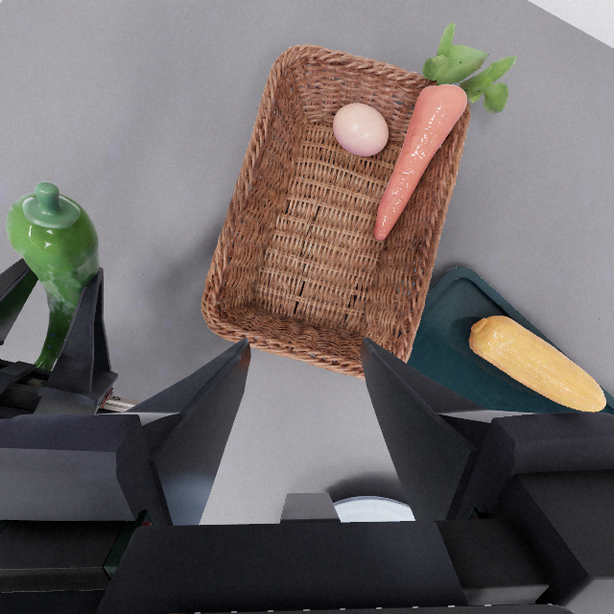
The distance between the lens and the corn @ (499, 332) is 26 cm.
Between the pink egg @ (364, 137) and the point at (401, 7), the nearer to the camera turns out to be the pink egg @ (364, 137).
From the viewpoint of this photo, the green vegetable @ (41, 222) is 12 cm away.
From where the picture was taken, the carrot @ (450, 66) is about 24 cm away.
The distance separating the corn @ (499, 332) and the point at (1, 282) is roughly 37 cm.
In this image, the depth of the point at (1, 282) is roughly 15 cm.
